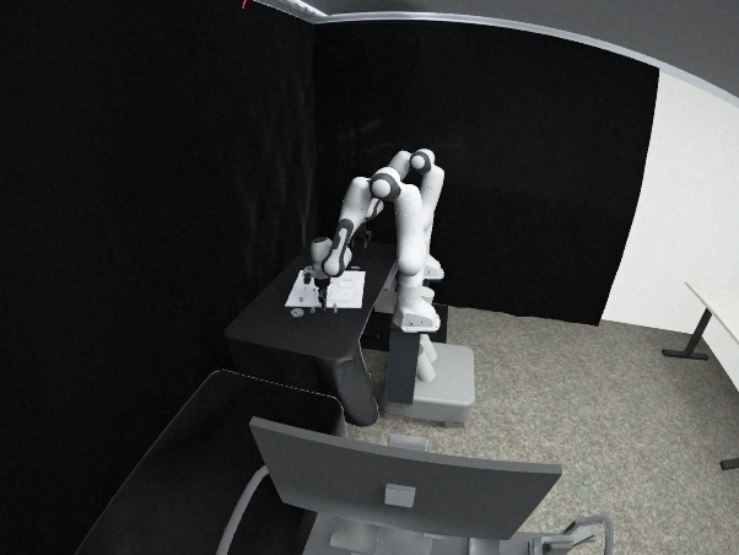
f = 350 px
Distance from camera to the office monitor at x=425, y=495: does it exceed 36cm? yes
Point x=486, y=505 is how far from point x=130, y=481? 110.9cm
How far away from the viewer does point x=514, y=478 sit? 49.6cm
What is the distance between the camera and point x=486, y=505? 55.5cm
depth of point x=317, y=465 59.9cm
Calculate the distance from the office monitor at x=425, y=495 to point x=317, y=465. 21.6cm
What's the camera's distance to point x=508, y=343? 263.6cm
